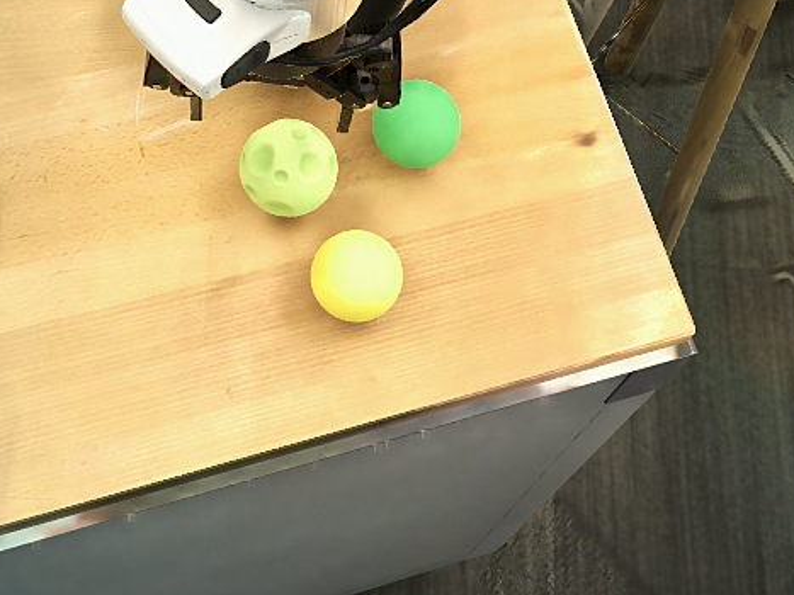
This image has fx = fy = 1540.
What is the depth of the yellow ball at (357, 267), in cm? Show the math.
Real span ≈ 5.9 cm
Edges: (357, 229), (357, 320)
Apparent span = 320 − 229 = 91 px
Depth = focal length × real span ÷ apparent span = 1540 × 5.9 ÷ 91 = 99.8 cm
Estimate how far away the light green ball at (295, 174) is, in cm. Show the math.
Real span ≈ 6.4 cm
Edges: (253, 132), (323, 202)
Apparent span = √((323 − 253)² + (202 − 132)²) = 99 px
Depth = focal length × real span ÷ apparent span = 1540 × 6.4 ÷ 99 = 99.6 cm
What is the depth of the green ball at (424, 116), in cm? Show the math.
Real span ≈ 6.0 cm
Edges: (386, 156), (448, 93)
Apparent span = √((448 − 386)² + (156 − 93)²) = 88 px
Depth = focal length × real span ÷ apparent span = 1540 × 6.0 ÷ 88 = 105.0 cm
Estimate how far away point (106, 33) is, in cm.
107.3
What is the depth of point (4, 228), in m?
1.01
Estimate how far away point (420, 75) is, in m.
1.10
